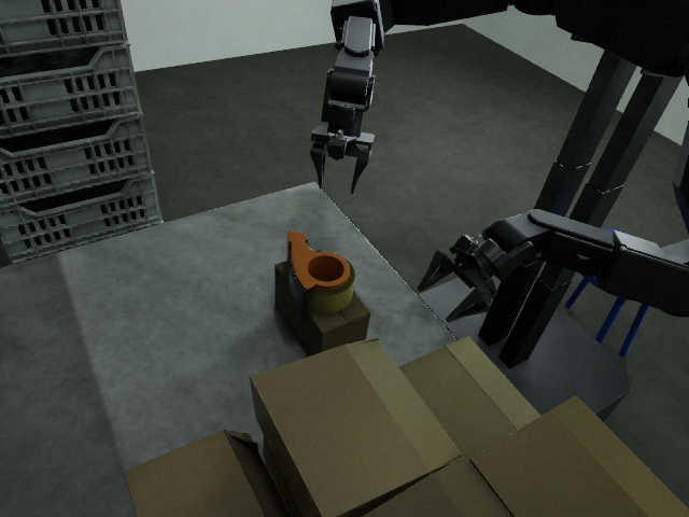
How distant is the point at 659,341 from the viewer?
205.2cm

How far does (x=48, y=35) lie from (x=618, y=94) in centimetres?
115.2

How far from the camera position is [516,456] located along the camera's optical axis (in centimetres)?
54.4

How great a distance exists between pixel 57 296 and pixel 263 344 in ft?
1.349

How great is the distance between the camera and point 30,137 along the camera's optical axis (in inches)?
47.64

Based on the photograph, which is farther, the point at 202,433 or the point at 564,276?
the point at 564,276

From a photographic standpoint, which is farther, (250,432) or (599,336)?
(599,336)

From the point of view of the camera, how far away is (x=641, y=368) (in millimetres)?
1947

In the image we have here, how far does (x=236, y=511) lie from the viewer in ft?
1.873

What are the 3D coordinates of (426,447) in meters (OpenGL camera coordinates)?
(0.086, -0.196, -0.546)

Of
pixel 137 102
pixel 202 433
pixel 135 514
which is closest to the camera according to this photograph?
pixel 135 514

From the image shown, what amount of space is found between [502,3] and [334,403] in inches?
33.18

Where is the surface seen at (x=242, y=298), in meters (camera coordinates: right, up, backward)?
(-0.203, -0.080, -1.047)

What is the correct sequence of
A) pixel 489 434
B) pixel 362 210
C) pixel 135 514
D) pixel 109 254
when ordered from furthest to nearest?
pixel 362 210 → pixel 109 254 → pixel 135 514 → pixel 489 434

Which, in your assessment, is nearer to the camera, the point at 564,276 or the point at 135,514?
the point at 135,514

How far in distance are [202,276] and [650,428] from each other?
1583 millimetres

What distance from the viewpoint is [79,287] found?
1032mm

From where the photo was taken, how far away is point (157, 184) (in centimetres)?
248.5

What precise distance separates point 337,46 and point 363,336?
52.5 centimetres

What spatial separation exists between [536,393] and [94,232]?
1.301 metres

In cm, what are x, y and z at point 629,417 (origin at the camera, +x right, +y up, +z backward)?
(97.1, -54.2, -179.2)

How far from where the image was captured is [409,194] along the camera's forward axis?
260.9 centimetres

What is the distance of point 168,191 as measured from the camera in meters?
2.457
